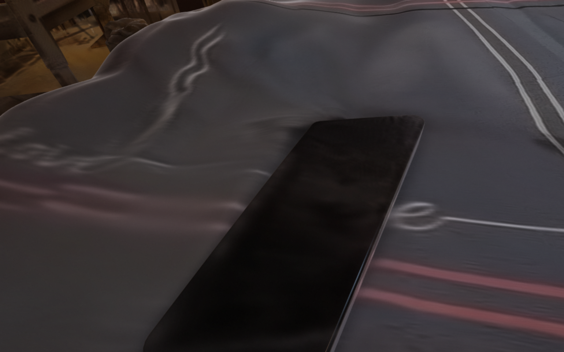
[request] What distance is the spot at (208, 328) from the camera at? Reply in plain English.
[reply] 96 millimeters.
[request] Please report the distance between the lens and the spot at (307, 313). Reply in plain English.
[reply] 96 millimeters, roughly.
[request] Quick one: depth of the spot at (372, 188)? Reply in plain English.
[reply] That's 130 millimeters.
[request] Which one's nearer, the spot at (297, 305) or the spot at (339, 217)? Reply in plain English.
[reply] The closer one is the spot at (297, 305).
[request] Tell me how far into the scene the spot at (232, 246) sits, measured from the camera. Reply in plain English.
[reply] Somewhere near 117 millimeters.
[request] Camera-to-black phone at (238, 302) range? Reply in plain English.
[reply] The depth is 101 millimeters.
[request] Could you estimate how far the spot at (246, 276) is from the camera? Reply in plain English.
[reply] It's 107 millimeters away.
